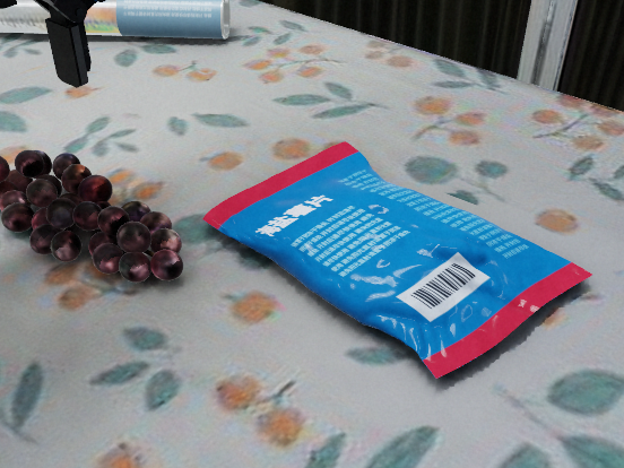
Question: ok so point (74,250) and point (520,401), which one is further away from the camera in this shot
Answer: That would be point (74,250).

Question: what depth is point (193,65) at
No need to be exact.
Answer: Depth: 66 cm.

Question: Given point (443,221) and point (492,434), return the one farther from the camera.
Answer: Point (443,221).

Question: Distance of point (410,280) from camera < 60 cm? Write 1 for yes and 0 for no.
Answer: 1

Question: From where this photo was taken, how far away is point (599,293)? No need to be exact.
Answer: The camera is 43 cm from point (599,293).

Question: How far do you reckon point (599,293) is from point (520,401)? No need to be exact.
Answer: Roughly 10 cm in a straight line.

